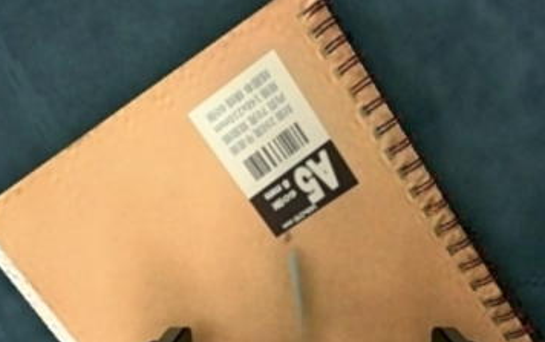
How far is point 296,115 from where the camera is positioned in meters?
0.150

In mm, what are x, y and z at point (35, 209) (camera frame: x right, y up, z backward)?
(-87, -16, -157)

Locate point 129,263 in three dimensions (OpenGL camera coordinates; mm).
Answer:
(-54, -36, -155)

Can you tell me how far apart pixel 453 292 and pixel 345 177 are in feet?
0.199

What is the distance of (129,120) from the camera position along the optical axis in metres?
0.154

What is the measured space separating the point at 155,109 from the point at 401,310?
11.8cm

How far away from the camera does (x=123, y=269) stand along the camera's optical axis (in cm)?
15.5

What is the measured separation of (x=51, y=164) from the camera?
157 mm

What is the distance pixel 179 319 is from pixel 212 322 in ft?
0.041

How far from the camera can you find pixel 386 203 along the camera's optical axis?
5.80 inches

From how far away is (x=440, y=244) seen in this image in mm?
146

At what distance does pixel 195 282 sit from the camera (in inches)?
6.02

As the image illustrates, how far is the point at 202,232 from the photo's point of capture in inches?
6.01

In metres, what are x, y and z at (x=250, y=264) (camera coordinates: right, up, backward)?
(-0.008, -0.036, -0.151)

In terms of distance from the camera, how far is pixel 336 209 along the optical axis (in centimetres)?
14.9
